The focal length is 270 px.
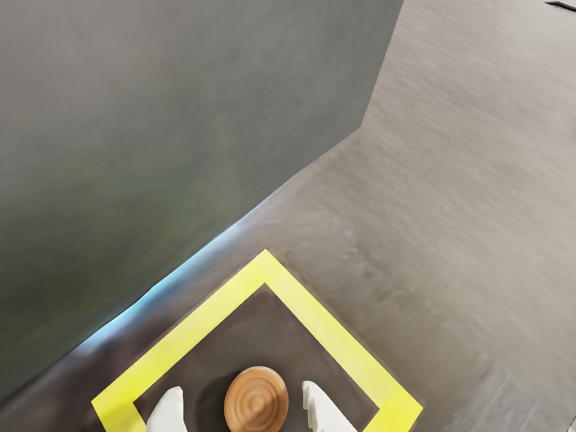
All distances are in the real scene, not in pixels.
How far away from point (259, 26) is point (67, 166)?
7.4 cm

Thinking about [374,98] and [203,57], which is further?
[374,98]

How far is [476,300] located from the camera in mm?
178

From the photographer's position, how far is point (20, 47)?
5.6cm

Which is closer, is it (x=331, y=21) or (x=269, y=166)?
(x=331, y=21)

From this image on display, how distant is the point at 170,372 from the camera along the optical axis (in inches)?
6.30

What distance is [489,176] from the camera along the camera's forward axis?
0.219 metres

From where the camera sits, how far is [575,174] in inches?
8.65

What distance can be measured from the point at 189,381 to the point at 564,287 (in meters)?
0.246

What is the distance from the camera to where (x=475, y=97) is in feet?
0.842

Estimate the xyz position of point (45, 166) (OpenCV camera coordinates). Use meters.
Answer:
(-0.066, -0.014, 0.075)

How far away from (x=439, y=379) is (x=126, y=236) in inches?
7.25

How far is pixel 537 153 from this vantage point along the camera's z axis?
0.229m

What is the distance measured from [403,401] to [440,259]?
3.63 inches

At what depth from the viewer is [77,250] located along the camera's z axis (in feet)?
0.342

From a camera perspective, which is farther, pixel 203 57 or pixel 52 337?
pixel 52 337

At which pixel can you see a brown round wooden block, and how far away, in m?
(253, 399), 0.139 m

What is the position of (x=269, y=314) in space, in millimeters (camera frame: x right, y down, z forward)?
(-12, 63, 174)
